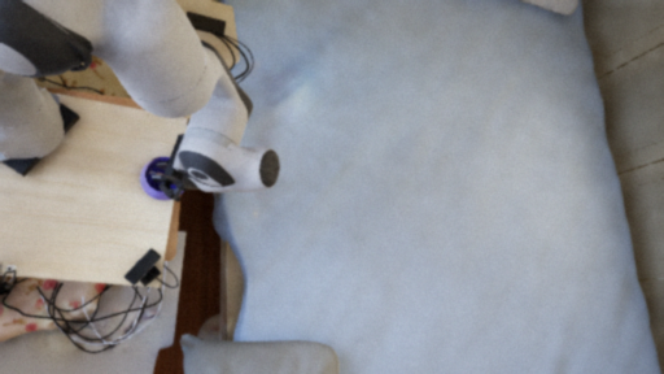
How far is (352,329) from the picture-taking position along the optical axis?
54.64 inches

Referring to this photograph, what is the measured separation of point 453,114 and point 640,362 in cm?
116.0

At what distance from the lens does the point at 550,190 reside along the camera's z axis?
1809 mm

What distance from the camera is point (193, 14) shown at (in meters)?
1.434

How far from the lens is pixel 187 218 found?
175.2 centimetres

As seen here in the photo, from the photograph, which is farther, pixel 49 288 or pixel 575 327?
pixel 575 327

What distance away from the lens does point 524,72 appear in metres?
1.930

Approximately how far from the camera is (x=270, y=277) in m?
1.354

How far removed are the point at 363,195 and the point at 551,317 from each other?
82.1 centimetres

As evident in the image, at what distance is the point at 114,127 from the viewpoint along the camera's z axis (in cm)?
106.8

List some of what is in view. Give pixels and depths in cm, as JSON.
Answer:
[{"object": "webcam", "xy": [153, 257], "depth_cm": 98.1}]

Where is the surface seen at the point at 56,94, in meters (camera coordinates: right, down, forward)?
(-0.619, -0.208, 1.042)

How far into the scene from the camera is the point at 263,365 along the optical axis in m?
1.216

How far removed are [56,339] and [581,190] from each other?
73.94 inches

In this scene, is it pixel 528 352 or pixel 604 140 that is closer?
pixel 528 352

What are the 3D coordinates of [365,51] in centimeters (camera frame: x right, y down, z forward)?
(11.9, -48.7, 166.5)

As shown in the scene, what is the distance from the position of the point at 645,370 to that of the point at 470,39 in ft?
4.663

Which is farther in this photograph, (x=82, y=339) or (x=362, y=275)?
(x=362, y=275)
